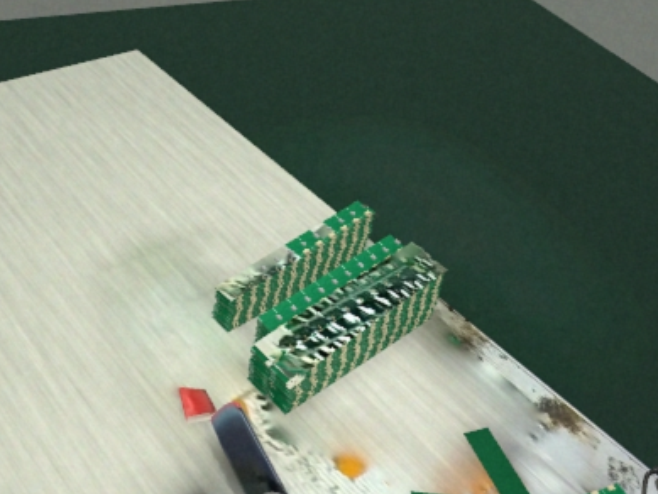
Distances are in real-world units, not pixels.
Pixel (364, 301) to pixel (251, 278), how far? about 0.135 metres
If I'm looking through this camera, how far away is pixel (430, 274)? about 0.927 metres
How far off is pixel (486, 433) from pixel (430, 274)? about 0.191 metres
